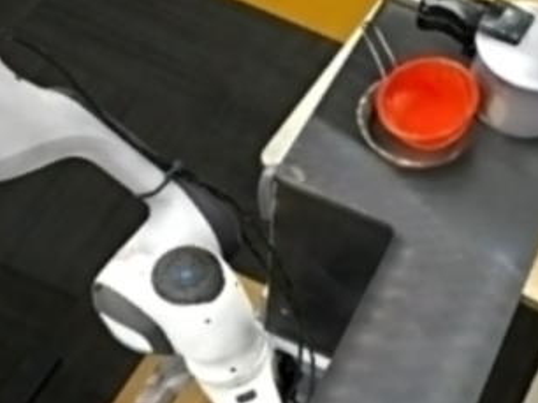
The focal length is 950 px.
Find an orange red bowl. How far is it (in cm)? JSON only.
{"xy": [421, 92], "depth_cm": 105.6}
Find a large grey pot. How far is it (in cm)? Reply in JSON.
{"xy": [510, 104], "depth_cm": 102.4}
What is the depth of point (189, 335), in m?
0.921
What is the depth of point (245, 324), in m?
0.951
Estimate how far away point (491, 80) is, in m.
1.018
